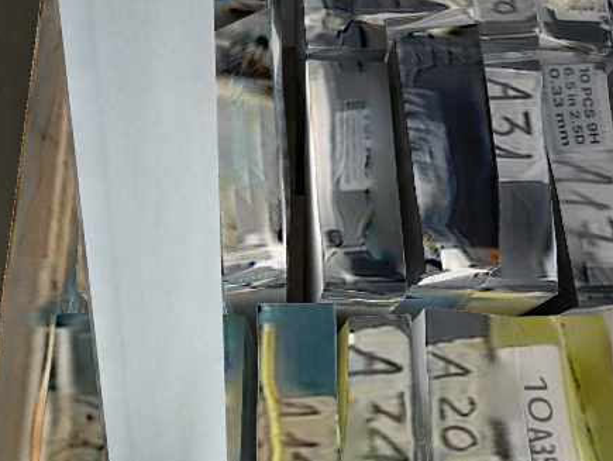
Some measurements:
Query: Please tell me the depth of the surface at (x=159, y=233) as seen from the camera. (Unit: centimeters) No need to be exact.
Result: 7 cm.
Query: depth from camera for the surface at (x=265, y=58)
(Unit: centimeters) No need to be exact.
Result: 26 cm.
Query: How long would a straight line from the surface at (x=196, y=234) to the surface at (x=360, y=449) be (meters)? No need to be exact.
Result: 0.17 m.
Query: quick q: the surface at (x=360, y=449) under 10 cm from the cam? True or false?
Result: False.
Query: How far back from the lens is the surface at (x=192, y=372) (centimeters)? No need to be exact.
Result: 10 cm.
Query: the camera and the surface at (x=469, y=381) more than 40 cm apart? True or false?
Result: False.
